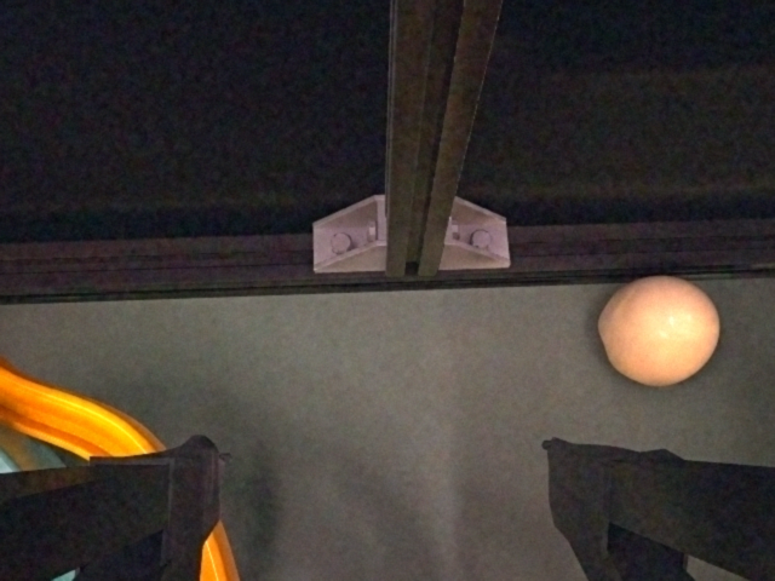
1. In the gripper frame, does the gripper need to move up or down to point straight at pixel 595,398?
down
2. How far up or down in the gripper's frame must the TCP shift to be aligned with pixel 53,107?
up: 69 mm
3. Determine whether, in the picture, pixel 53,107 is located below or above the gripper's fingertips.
above
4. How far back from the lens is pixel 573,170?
approx. 270 mm
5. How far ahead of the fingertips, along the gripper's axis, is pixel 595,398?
approx. 147 mm
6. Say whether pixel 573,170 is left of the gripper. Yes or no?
no
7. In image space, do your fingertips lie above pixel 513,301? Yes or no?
no
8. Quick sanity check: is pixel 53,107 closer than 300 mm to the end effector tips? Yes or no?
yes
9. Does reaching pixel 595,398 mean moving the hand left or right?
right
